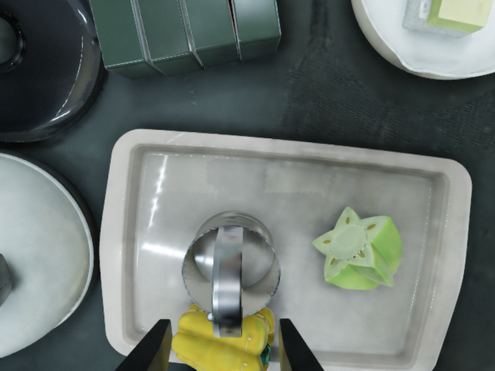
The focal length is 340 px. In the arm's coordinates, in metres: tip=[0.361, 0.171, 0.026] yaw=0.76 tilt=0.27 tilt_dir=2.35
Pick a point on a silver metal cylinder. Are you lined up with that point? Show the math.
Silver metal cylinder: at (233, 298)
Where the gripper would land: (227, 313)
Error right in the picture ≈ 0.003 m
Error up in the picture ≈ 0.006 m
Picture right, in the arm's axes = (cos(yaw), sin(yaw)) = (cos(0.76), sin(0.76)) = (0.725, 0.689)
Picture up, in the arm's axes = (-sin(yaw), cos(yaw)) = (-0.689, 0.725)
Move = error right × picture right + error up × picture up = 0.003 × (0.725, 0.689) + 0.006 × (-0.689, 0.725) = (-0.002, 0.006) m
Target = tip + move = (0.361, 0.171) + (-0.002, 0.006) = (0.359, 0.177) m
Distance to move = √((-0.002)² + 0.006²) = 0.006 m
Lined up (within 0.02 m)? 0.006 < 0.02, so yes
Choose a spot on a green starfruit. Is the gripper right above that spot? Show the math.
Green starfruit: at (368, 244)
Where the gripper would land: (227, 313)
Error right in the picture ≈ 0.073 m
Error up in the picture ≈ 0.017 m
Picture right, in the arm's axes = (cos(yaw), sin(yaw)) = (cos(0.76), sin(0.76)) = (0.725, 0.689)
Picture up, in the arm's axes = (-sin(yaw), cos(yaw)) = (-0.689, 0.725)
Move = error right × picture right + error up × picture up = 0.073 × (0.725, 0.689) + 0.017 × (-0.689, 0.725) = (0.041, 0.063) m
Target = tip + move = (0.361, 0.171) + (0.041, 0.063) = (0.402, 0.234) m
Distance to move = √(0.041² + 0.063²) = 0.075 m
Lined up (within 0.02 m)? 0.075 ≥ 0.02, so no
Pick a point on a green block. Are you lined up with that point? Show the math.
Green block: at (214, 22)
Where the gripper would land: (227, 313)
Error right in the picture ≈ -0.008 m
Error up in the picture ≈ 0.130 m
Picture right, in the arm's axes = (cos(yaw), sin(yaw)) = (cos(0.76), sin(0.76)) = (0.725, 0.689)
Picture up, in the arm's axes = (-sin(yaw), cos(yaw)) = (-0.689, 0.725)
Move = error right × picture right + error up × picture up = -0.008 × (0.725, 0.689) + 0.130 × (-0.689, 0.725) = (-0.095, 0.089) m
Target = tip + move = (0.361, 0.171) + (-0.095, 0.089) = (0.266, 0.260) m
Distance to move = √((-0.095)² + 0.089²) = 0.130 m
Lined up (within 0.02 m)? 0.130 ≥ 0.02, so no
